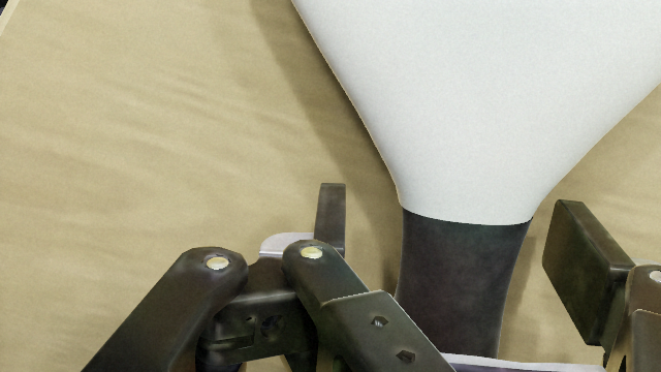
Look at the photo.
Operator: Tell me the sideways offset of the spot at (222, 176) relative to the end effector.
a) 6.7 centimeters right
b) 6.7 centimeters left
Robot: b) 6.7 centimeters left
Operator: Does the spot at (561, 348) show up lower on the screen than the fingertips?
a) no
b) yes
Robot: b) yes
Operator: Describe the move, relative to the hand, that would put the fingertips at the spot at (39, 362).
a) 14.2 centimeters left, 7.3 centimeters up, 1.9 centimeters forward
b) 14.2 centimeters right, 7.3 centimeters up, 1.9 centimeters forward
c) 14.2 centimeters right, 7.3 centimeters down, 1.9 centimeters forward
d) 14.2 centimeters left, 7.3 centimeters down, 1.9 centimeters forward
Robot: d) 14.2 centimeters left, 7.3 centimeters down, 1.9 centimeters forward
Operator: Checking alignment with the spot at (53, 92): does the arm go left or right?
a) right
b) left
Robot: b) left
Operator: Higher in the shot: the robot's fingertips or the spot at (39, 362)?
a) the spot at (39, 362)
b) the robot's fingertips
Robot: b) the robot's fingertips
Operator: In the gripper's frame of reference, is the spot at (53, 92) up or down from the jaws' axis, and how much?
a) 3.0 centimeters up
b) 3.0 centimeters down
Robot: a) 3.0 centimeters up
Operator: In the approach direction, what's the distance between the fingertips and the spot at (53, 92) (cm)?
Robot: 1.9 centimeters
